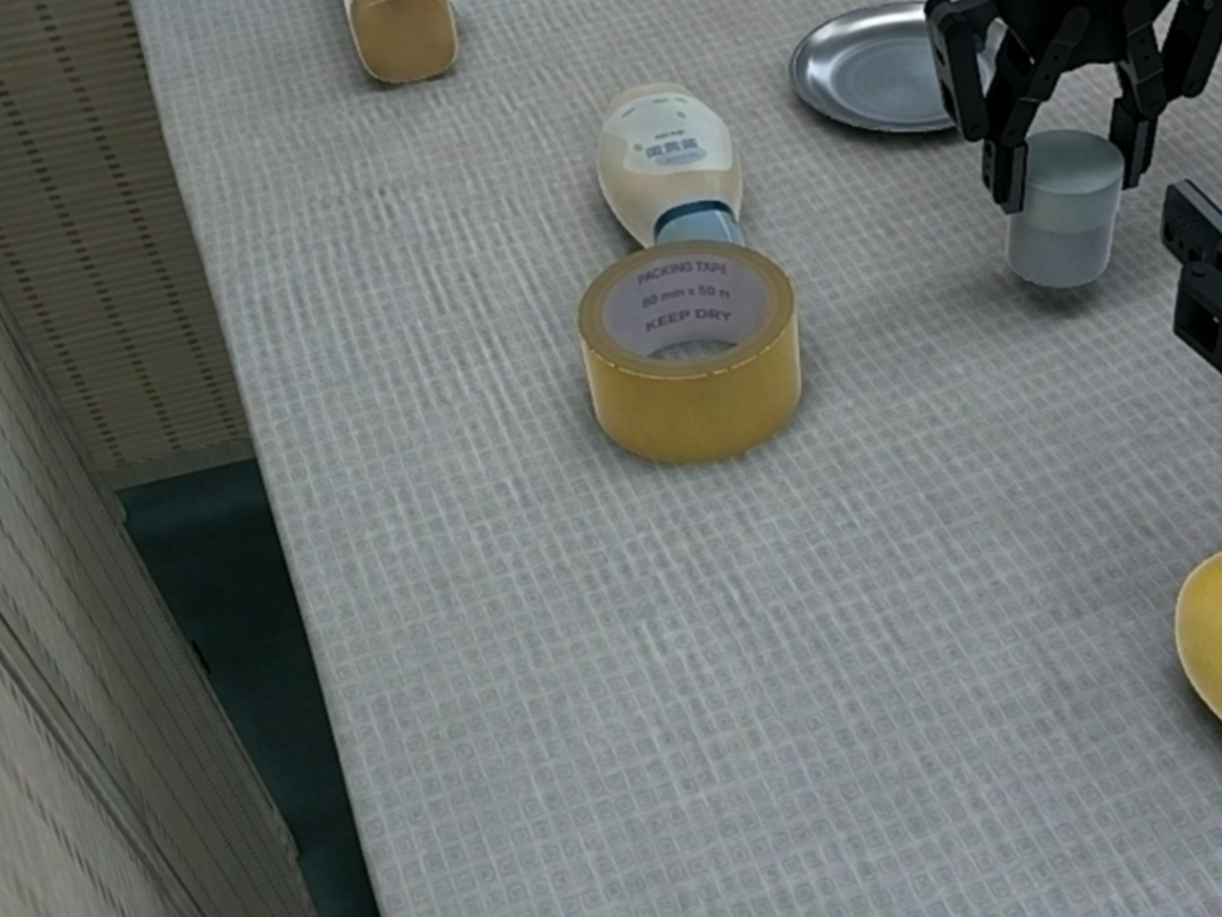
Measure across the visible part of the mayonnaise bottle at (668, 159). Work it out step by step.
Actual size ≈ 7.2 cm
Edges: (598, 180), (733, 140)
Size in pixels = sqrt((733 - 598)^2 + (180 - 140)^2) = 141 px
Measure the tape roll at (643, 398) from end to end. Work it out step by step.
Actual size ≈ 9.3 cm
Edges: (588, 372), (797, 330)
Size in pixels = sqrt((797 - 588)^2 + (372 - 330)^2) = 213 px
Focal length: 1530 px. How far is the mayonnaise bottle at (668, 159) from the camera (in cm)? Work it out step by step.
Depth = focal length * actual size / size in pixels = 1530 * 7.2 / 141 = 78.1 cm
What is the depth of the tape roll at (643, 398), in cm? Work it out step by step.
Depth = focal length * actual size / size in pixels = 1530 * 9.3 / 213 = 66.8 cm
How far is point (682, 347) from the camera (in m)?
0.74
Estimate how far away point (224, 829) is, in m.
1.00
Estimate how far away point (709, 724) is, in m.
0.59
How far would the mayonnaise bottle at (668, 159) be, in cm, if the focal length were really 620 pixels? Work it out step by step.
Depth = focal length * actual size / size in pixels = 620 * 7.2 / 141 = 31.7 cm
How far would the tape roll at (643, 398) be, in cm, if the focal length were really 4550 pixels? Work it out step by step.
Depth = focal length * actual size / size in pixels = 4550 * 9.3 / 213 = 198.7 cm
